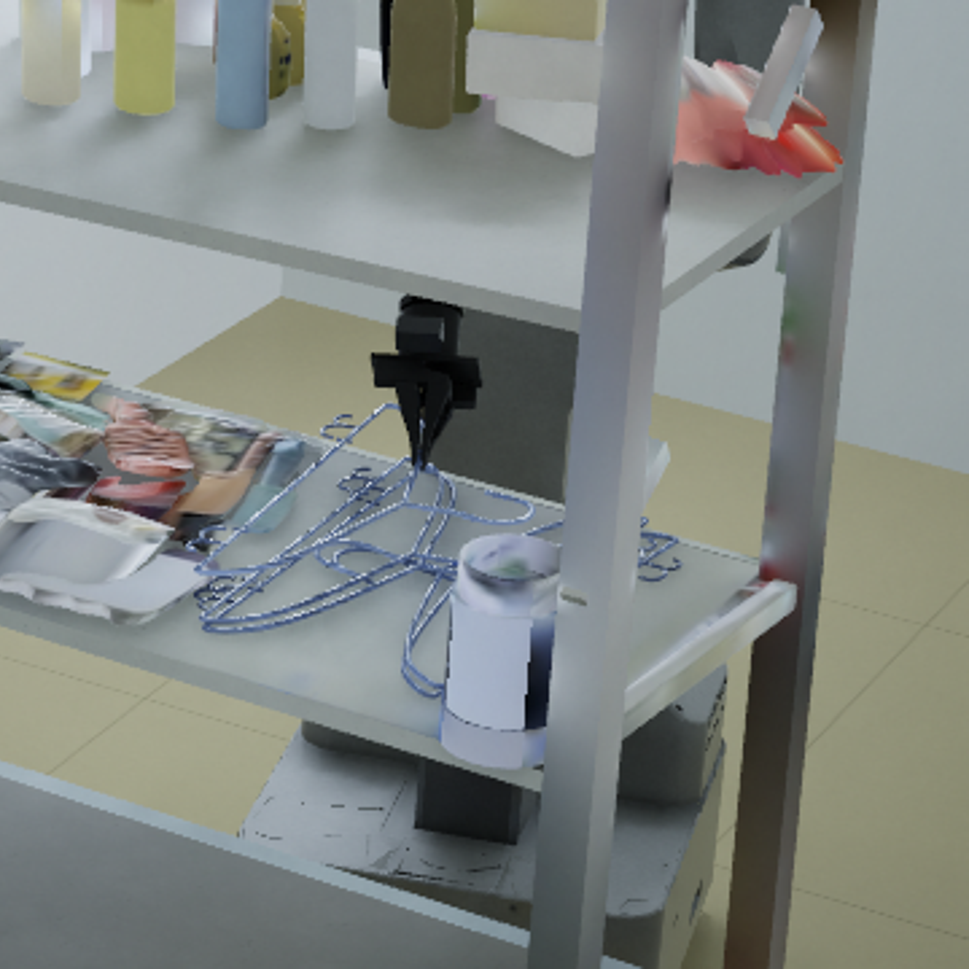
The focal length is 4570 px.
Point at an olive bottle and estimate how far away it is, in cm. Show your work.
Pixel: (415, 95)
Edges: (419, 128), (424, 8)
Apparent span = √((424 − 419)² + (128 − 8)²) = 120 px
Real span ≈ 11.1 cm
Distance from the camera = focal length × real span / apparent span = 4570 × 11.1 / 120 = 422.7 cm
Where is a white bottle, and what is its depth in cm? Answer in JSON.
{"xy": [329, 79], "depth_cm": 408.0}
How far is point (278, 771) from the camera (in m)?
5.418
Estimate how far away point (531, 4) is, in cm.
402.1
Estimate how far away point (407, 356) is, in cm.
429.6
